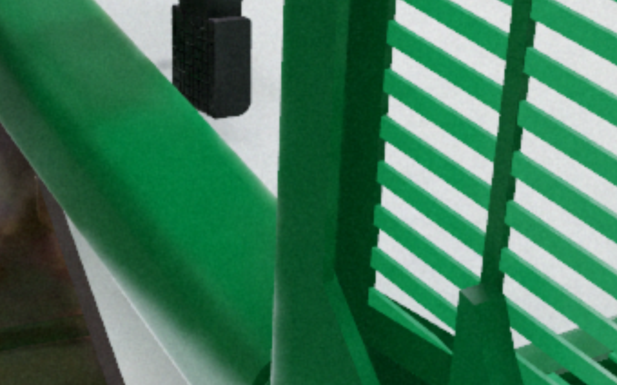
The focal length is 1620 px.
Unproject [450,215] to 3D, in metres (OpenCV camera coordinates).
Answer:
(0.016, 0.003, 0.183)

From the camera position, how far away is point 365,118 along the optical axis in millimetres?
191

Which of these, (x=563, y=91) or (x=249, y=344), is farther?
(x=249, y=344)

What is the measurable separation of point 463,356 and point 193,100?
130 millimetres

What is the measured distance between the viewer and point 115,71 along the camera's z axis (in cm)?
27.3

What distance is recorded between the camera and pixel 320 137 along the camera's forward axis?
0.18 meters

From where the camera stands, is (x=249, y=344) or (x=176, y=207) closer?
(x=249, y=344)

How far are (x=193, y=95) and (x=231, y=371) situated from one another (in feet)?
0.30

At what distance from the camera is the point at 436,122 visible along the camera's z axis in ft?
0.59

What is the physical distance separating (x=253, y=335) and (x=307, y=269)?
2.9 centimetres

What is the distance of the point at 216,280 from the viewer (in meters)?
0.23

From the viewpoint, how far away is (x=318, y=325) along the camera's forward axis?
0.627 feet

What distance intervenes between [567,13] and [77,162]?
11.9cm

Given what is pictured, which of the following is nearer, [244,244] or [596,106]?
[596,106]

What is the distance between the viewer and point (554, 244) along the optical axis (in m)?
0.17

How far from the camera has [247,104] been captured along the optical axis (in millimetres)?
296

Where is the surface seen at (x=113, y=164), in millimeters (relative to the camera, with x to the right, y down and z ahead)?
(-30, -4, 251)

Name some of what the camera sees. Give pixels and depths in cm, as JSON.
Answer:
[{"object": "green plastic organizer", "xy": [363, 369], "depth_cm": 18.5}]
